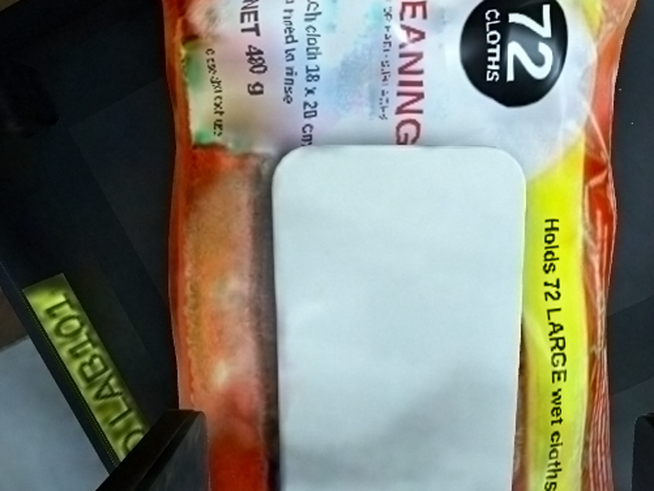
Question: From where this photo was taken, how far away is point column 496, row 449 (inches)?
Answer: about 4.6 in

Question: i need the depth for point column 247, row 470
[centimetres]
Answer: about 13.4 cm

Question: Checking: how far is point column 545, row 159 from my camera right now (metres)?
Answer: about 0.107 m

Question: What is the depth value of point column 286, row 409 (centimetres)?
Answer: about 12.1 cm

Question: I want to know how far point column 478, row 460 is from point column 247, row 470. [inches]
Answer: about 2.6 in

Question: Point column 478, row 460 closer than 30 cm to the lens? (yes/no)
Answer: yes

